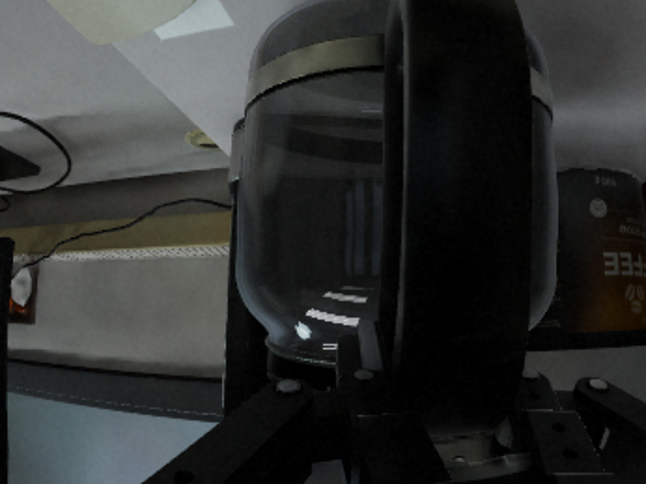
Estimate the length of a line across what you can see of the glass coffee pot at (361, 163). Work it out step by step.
Physical size ≈ 12.8 cm
Edges: (237, 197), (557, 207)
Apparent size = √((557 − 237)² + (207 − 197)²) = 320 px
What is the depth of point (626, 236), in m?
0.40
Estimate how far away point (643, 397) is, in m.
0.54
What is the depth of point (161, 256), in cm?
82.2
